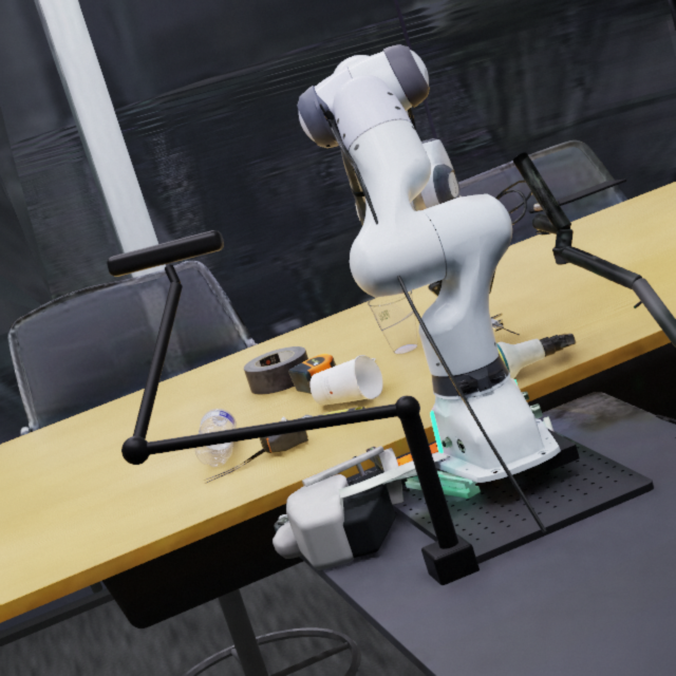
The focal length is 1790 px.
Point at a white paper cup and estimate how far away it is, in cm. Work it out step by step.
Pixel: (362, 369)
Edge pixels: (310, 384), (382, 375)
Span in pixels = √((382 - 310)² + (384 - 375)²) = 73 px
Real span ≈ 13.2 cm
Depth = focal length × real span / span in pixels = 1790 × 13.2 / 73 = 323.7 cm
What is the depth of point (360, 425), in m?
3.137
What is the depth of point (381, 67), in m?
2.846
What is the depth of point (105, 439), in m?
3.517
